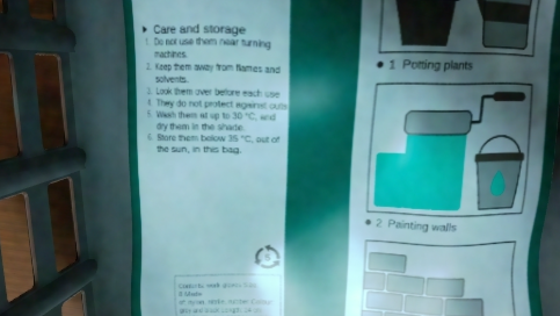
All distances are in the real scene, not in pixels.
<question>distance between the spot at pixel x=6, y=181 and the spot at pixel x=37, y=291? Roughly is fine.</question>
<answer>around 3 cm</answer>
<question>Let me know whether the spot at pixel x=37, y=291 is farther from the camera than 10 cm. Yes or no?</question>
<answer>yes</answer>
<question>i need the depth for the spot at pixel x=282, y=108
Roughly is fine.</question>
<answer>around 18 cm</answer>
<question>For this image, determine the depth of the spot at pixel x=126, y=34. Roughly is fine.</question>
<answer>around 19 cm</answer>
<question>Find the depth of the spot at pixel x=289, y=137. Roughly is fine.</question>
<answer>around 18 cm</answer>
